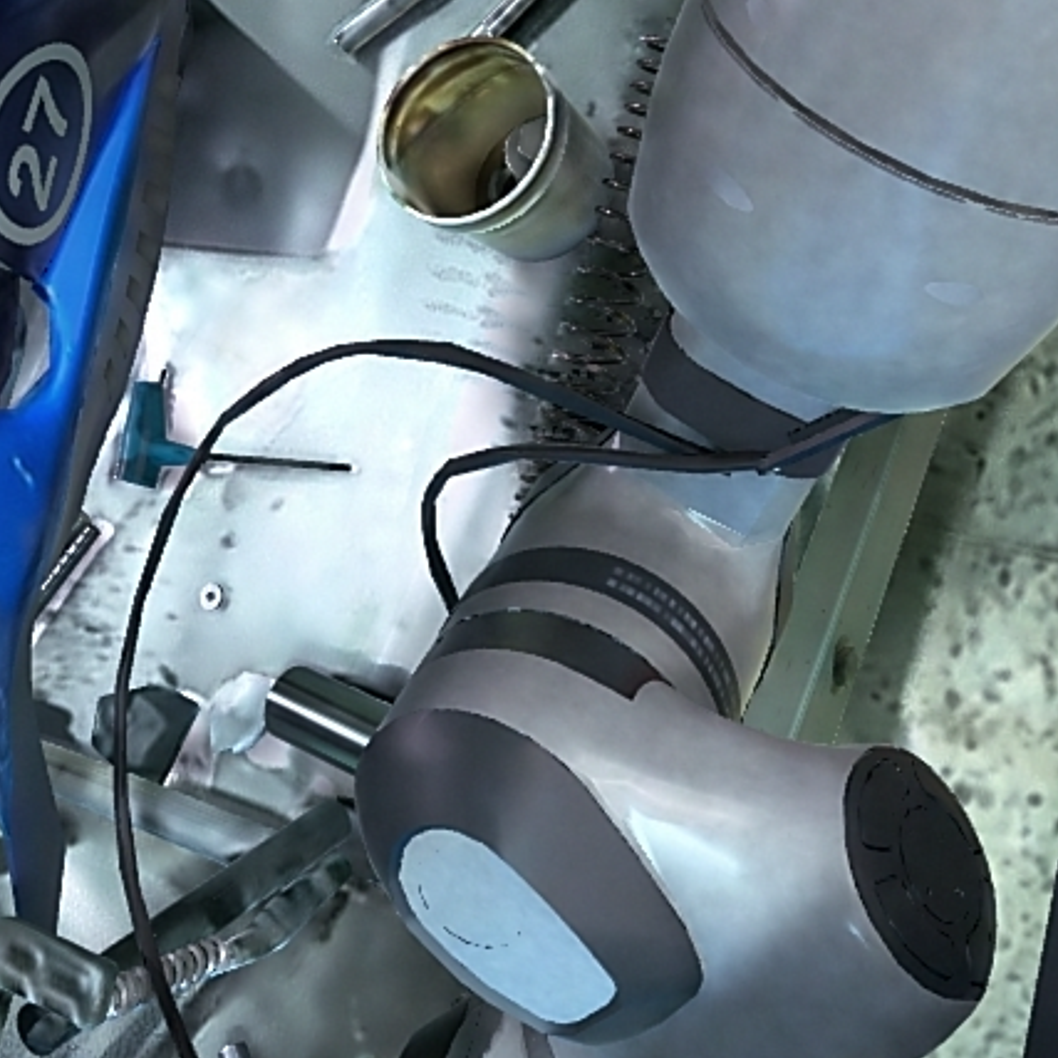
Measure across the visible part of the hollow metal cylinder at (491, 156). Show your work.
Real size: about 11.9 cm
Edge pixels: (406, 70), (580, 245)
Size in the image = sqrt((580 - 406)^2 + (245 - 70)^2) = 247 px
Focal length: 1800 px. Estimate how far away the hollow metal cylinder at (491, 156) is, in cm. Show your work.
Depth = focal length * real size / size in the image = 1800 * 11.9 / 247 = 86.7 cm
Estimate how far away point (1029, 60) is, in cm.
33.0
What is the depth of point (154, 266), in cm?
67.4
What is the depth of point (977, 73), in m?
0.333
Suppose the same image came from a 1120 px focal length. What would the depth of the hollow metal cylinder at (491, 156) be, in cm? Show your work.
Depth = focal length * real size / size in the image = 1120 * 11.9 / 247 = 54.0 cm
